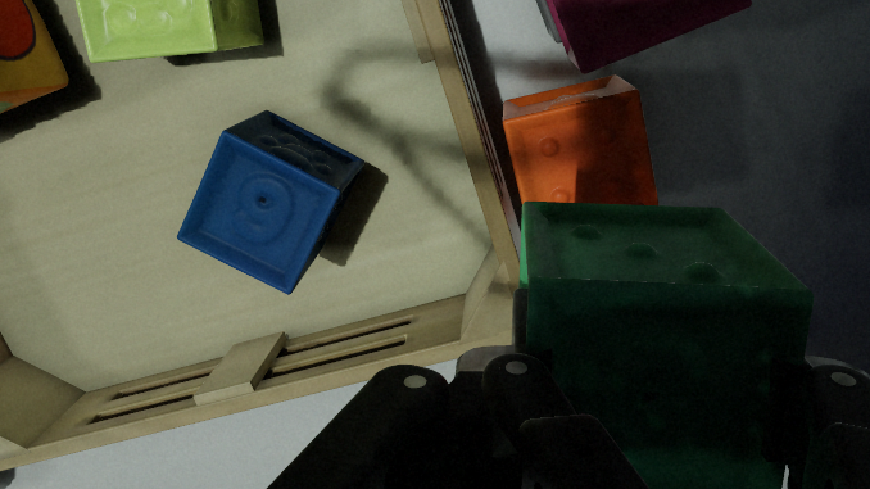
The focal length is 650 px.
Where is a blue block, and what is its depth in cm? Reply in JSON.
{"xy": [268, 208], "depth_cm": 27.5}
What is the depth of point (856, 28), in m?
0.294
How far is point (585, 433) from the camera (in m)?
0.094
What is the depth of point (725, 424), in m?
0.135
